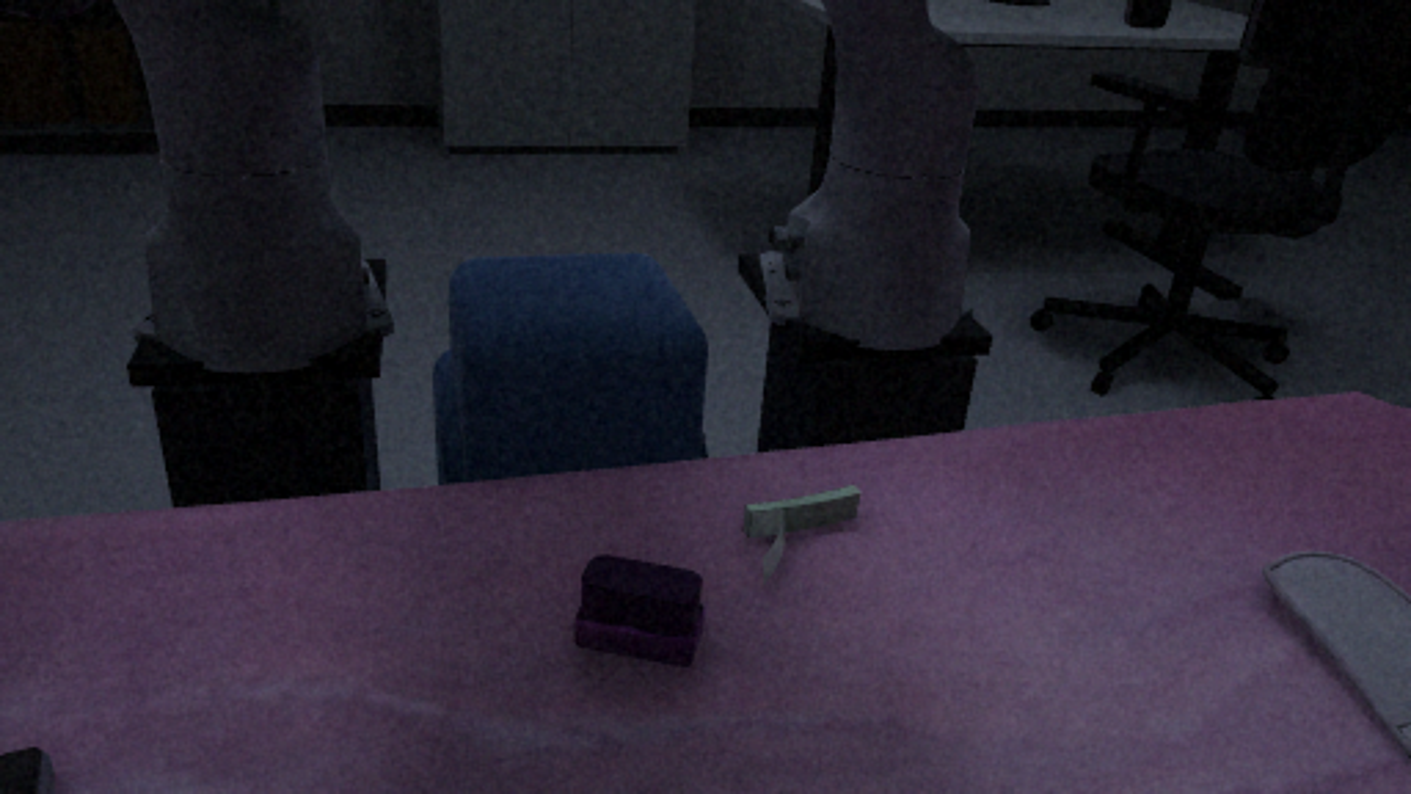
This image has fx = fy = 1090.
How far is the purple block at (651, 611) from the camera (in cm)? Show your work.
Physical size: about 6.2 cm
Edge pixels: (581, 599), (702, 621)
Size in the image = sqrt((702 - 581)^2 + (621 - 599)^2) = 123 px
Depth = focal length * physical size / size in the image = 1090 * 6.2 / 123 = 54.9 cm
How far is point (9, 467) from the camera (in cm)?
196.9
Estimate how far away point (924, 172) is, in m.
0.840
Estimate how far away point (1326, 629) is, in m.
0.601
